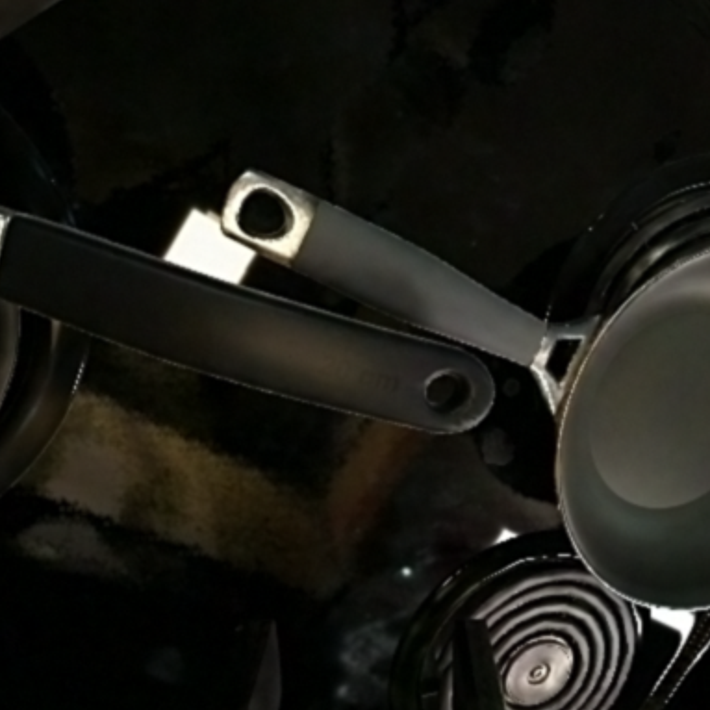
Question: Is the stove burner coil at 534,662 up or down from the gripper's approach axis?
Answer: Down

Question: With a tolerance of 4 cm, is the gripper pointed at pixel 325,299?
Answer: No

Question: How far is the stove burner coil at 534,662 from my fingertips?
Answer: 29.6 cm

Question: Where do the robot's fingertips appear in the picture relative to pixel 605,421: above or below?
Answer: Below

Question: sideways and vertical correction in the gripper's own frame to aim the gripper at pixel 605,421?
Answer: 13.3 cm right, 2.5 cm down

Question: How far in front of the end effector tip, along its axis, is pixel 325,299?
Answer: 17.5 cm

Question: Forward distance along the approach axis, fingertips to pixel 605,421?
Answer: 20.5 cm

